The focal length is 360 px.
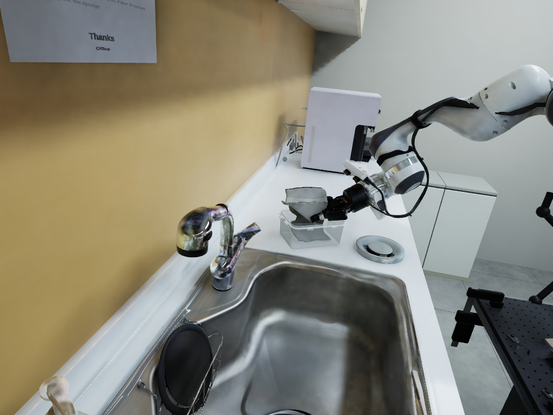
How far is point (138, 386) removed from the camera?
1.958 ft

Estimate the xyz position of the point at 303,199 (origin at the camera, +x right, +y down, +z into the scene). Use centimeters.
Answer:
(7.8, -2.4, 104.6)

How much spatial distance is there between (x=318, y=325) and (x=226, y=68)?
2.503 feet

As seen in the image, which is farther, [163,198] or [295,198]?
[295,198]

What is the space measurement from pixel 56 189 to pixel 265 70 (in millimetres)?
1082

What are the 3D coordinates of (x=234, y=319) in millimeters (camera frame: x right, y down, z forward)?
(-98, 259, 832)

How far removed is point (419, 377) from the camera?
2.171 feet

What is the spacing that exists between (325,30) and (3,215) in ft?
8.175

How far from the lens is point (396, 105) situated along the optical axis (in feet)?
8.744

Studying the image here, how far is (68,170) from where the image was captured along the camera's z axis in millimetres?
485

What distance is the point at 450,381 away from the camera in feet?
2.160

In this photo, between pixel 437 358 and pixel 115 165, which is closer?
pixel 115 165

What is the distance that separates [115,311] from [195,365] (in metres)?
0.187

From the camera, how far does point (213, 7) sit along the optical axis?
0.840 metres

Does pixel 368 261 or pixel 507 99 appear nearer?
pixel 507 99

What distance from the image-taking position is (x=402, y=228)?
126.9 cm

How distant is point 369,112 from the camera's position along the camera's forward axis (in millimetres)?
1666

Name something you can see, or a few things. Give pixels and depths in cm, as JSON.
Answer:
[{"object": "clear container", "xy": [296, 236], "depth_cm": 103.5}, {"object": "white water dispenser", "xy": [345, 107], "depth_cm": 167.7}, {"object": "round sink drain cover", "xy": [369, 250], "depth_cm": 108.0}, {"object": "silver faucet", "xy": [226, 275], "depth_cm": 81.3}]
